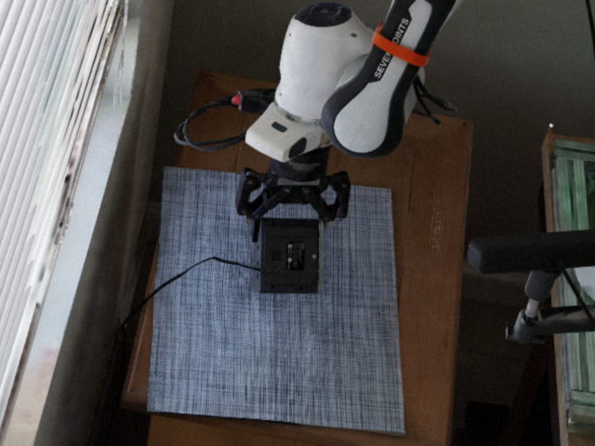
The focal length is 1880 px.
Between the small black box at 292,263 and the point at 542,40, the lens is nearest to the small black box at 292,263.
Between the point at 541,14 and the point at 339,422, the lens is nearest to the point at 339,422.
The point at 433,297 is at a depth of 2.6 meters.
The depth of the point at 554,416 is 2.4 meters.
